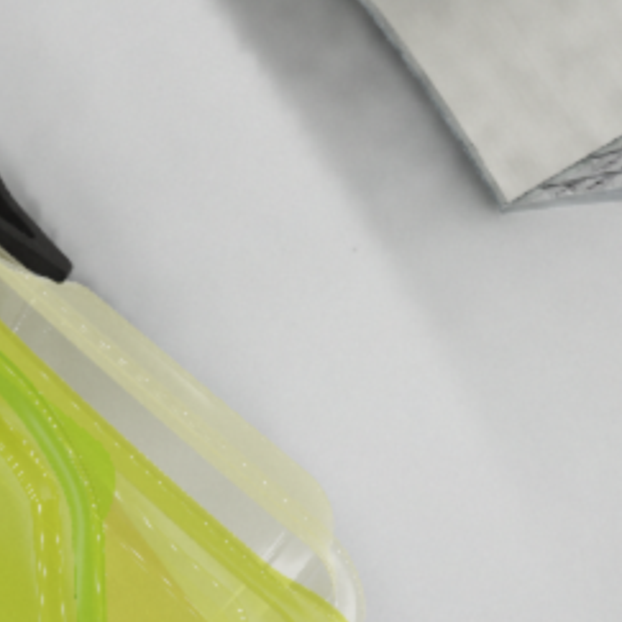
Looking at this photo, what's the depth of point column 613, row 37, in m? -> about 0.203 m
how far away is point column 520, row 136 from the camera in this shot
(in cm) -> about 20.9 cm
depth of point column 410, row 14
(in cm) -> about 20.5 cm
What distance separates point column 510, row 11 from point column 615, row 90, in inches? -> about 2.0 in
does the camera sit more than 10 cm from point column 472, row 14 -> yes
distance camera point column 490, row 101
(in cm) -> about 20.7 cm
